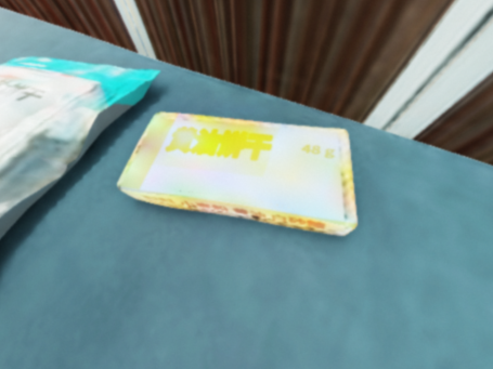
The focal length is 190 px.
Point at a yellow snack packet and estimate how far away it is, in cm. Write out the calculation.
Pixel: (301, 180)
Endpoints: (135, 148), (353, 184)
Span in the image = √((353 − 135)² + (184 − 148)²) = 221 px
Actual span ≈ 14.7 cm
Depth = focal length × actual span / span in the image = 190 × 14.7 / 221 = 12.6 cm
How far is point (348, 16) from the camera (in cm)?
17.4
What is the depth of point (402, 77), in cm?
19.0
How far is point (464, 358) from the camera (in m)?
0.093
